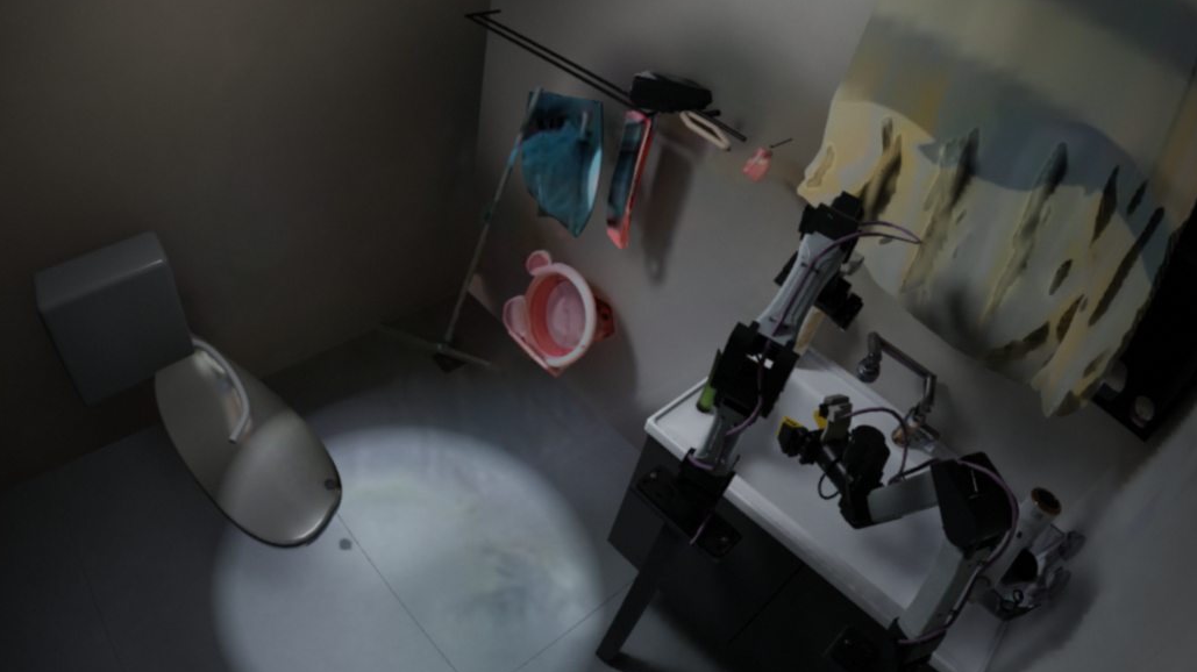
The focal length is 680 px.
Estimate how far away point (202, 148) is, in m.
1.570
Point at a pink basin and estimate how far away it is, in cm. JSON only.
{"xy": [557, 327], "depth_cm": 209.2}
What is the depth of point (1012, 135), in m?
0.921
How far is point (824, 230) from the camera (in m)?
0.894
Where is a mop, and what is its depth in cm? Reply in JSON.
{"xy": [485, 214], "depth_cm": 198.2}
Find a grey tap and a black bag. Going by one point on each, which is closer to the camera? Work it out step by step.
Grey tap: pixel (863, 372), depth: about 125.2 cm
Black bag: pixel (676, 88), depth: about 150.8 cm
Comparison: 125.2 < 150.8
Closer to the camera: grey tap
